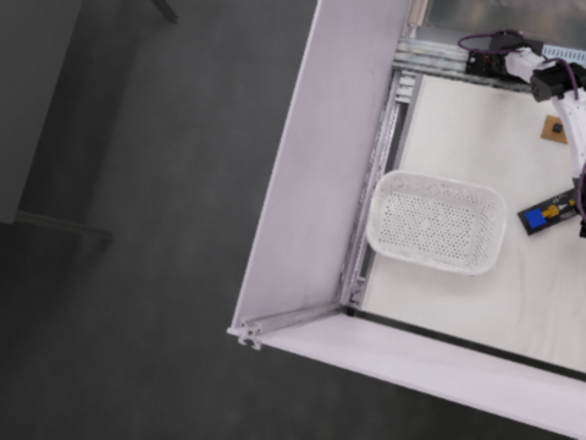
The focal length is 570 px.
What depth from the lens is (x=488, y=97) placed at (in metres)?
1.598

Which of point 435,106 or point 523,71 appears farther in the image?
point 435,106

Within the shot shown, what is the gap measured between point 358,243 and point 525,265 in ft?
1.507

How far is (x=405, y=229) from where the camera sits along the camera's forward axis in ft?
5.211

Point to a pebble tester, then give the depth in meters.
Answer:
(558, 212), 1.507 meters

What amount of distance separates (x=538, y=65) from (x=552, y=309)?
24.99 inches

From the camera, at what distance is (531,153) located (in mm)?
1554

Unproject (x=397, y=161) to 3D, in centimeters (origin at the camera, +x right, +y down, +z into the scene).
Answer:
(30.2, -16.6, 162.6)

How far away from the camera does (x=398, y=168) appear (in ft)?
5.326

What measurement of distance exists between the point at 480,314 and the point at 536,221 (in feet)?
0.939

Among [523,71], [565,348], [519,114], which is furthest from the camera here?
[519,114]

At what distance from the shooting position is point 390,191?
1611mm

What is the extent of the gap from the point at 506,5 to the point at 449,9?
156 mm

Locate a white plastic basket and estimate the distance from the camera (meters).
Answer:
(386,194), 1.612 meters

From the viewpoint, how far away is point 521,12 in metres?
1.607

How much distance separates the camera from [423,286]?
156.4 centimetres

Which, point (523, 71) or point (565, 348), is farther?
point (565, 348)

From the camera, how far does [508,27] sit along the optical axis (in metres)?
1.609

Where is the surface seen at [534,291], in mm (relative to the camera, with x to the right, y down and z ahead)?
(645, 190, 1506)
